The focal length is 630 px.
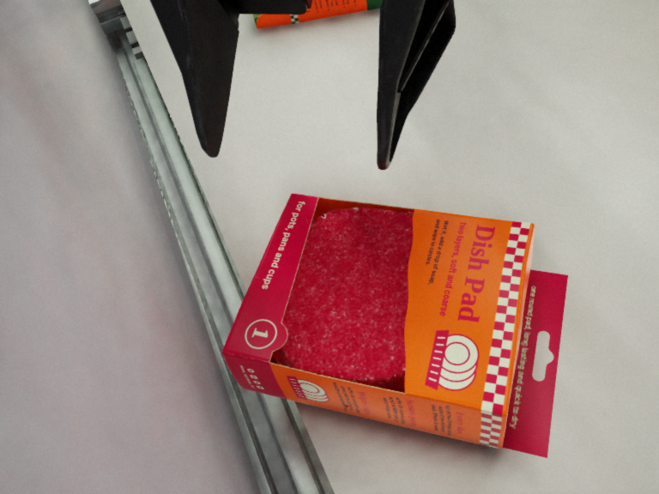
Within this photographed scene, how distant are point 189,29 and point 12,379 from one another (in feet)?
0.64

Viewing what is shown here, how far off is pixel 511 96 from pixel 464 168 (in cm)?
7.4

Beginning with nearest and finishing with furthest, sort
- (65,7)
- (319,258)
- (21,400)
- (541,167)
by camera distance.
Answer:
(21,400) → (319,258) → (541,167) → (65,7)

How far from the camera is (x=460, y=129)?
417mm

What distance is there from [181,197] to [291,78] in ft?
0.42

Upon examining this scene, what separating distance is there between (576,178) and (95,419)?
313 mm

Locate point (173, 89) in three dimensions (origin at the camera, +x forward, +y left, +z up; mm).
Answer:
(499, 123, 125)

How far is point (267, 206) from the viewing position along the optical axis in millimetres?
404

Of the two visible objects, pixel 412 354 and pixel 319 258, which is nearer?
pixel 412 354

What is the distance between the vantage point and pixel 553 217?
1.184 feet

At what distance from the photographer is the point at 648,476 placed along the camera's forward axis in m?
0.27

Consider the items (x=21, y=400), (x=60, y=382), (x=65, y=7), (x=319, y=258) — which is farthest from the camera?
(x=65, y=7)

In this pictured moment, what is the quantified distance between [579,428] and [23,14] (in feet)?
1.01

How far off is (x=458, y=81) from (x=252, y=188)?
16.5cm

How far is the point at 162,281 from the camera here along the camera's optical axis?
1.062ft

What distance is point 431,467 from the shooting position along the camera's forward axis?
0.29m

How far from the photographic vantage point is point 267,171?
424mm

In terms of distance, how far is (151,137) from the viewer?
55.4 centimetres

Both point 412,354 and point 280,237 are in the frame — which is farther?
point 280,237

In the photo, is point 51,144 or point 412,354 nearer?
point 51,144

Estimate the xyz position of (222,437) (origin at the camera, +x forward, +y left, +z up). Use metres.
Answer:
(0.298, 0.051, -0.090)

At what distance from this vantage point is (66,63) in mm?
328

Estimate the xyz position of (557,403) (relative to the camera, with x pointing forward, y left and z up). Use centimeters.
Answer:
(29.5, -10.7, -7.3)
